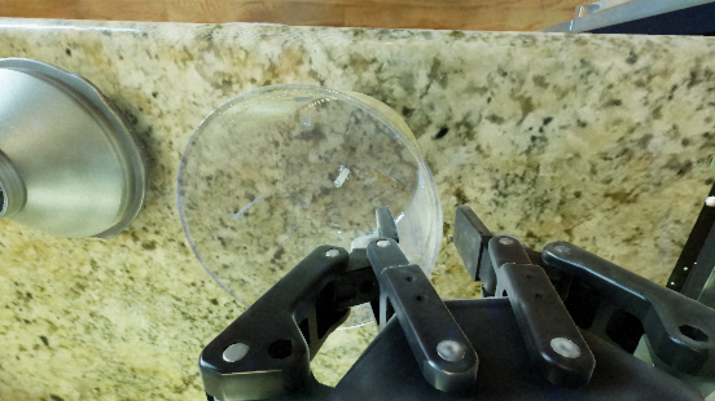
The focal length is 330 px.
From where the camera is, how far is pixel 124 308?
36.7cm

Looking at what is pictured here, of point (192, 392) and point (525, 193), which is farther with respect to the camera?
point (192, 392)

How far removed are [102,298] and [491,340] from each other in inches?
16.55

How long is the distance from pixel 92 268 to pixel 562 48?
1.495 ft

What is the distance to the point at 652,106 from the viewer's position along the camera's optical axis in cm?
20.9

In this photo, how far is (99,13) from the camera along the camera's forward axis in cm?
118.8

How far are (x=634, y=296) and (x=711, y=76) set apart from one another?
0.21 m

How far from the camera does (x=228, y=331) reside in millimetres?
80

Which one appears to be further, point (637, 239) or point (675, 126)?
point (637, 239)

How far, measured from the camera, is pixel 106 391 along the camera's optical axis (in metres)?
0.43

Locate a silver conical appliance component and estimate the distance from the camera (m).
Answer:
(30,155), 0.227 m

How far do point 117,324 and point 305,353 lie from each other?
15.94 inches

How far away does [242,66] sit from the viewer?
0.822 feet

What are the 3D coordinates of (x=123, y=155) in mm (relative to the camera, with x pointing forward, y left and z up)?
(256, 166, 31)

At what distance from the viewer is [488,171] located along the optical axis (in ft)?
0.80

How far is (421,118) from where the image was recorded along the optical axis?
24.0 cm

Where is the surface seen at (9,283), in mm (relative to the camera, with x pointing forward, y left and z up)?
(380, 364, -91)

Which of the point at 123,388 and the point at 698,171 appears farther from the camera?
the point at 123,388
